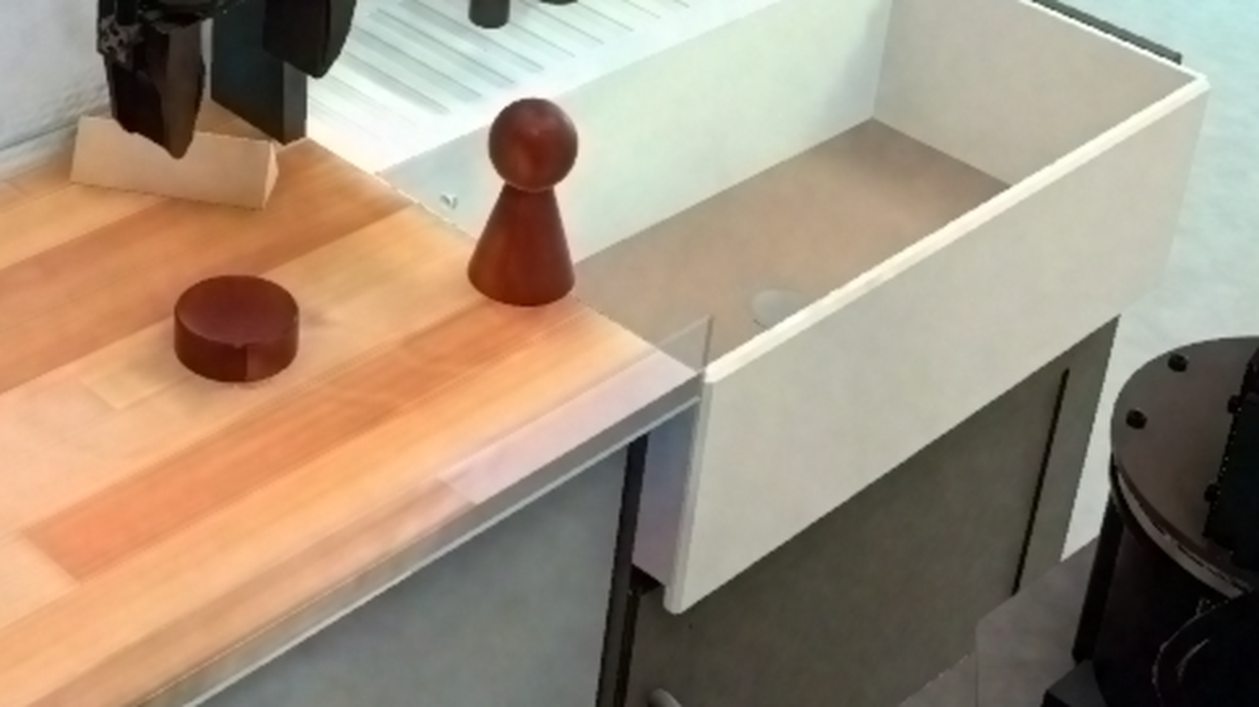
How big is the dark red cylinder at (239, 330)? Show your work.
True span ~ 4.1 cm
Edges: (174, 330), (298, 330)
Span in the image = 298 - 174 = 124 px
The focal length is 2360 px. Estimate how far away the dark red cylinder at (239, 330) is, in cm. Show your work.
Depth = focal length * true span / span in the image = 2360 * 4.1 / 124 = 78.0 cm
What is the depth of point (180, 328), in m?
0.778
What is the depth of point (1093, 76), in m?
1.052
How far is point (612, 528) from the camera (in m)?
0.833
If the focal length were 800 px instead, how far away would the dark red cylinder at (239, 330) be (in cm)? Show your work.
Depth = focal length * true span / span in the image = 800 * 4.1 / 124 = 26.5 cm
